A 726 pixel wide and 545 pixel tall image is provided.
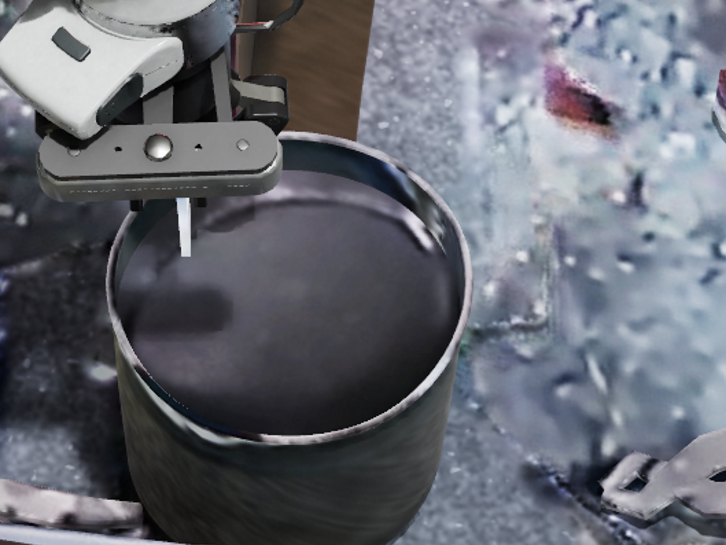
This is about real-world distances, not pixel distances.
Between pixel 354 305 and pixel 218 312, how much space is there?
7.7cm

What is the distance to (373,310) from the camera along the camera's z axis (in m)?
1.727

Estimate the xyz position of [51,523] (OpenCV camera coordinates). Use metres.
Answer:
(-0.184, 0.148, 1.791)

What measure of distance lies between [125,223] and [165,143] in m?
0.203

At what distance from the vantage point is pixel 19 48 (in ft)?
4.911

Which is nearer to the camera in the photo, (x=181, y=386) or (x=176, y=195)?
(x=176, y=195)

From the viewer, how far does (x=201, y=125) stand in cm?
151.5

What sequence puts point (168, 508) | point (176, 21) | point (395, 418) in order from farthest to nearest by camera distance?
point (168, 508) → point (395, 418) → point (176, 21)

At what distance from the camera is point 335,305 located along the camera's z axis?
1727 millimetres

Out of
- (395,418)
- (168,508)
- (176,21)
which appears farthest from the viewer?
(168,508)

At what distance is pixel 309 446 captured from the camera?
1653 millimetres

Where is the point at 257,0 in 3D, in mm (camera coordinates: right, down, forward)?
(-61, -157, 1752)

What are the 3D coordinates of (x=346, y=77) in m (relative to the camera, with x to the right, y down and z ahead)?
(-0.010, -0.118, 1.839)

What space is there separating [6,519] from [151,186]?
35.2 cm

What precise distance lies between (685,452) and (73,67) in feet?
1.713

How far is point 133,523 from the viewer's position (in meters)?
1.811

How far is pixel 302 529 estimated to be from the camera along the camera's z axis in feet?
5.727

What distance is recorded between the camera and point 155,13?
4.822 feet

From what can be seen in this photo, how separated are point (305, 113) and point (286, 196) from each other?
120mm

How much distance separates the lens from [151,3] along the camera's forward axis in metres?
1.465

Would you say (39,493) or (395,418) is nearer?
(395,418)

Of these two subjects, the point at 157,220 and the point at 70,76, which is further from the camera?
the point at 157,220

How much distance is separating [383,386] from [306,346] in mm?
50
